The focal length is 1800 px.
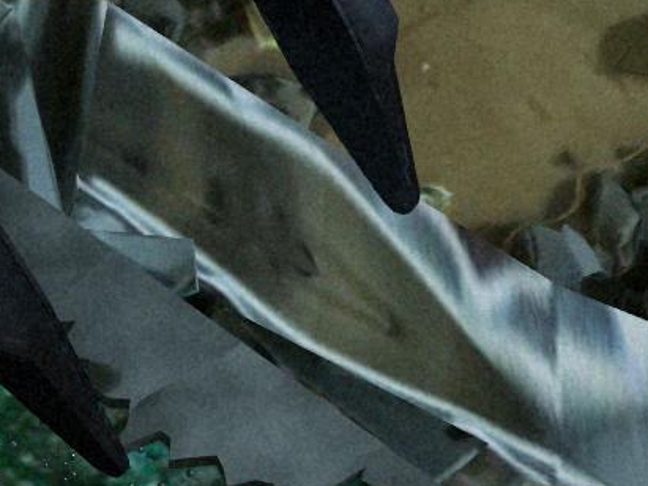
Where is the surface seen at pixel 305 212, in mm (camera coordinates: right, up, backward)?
(-4, 7, -428)

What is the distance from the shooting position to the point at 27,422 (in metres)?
0.36

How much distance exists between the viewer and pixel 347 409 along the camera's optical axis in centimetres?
40.3

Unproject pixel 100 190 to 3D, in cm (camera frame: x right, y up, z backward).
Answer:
(-5.5, 1.3, -44.5)

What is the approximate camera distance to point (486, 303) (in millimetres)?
403

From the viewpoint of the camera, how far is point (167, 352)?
1.227 feet

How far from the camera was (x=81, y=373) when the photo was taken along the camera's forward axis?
294 mm

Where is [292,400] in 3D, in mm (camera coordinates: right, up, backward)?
(-7, -32, -369)

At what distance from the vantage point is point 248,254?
436 mm

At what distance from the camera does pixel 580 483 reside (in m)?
0.40

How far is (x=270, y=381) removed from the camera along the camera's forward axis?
0.37 m

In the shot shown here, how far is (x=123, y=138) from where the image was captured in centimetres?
45.1
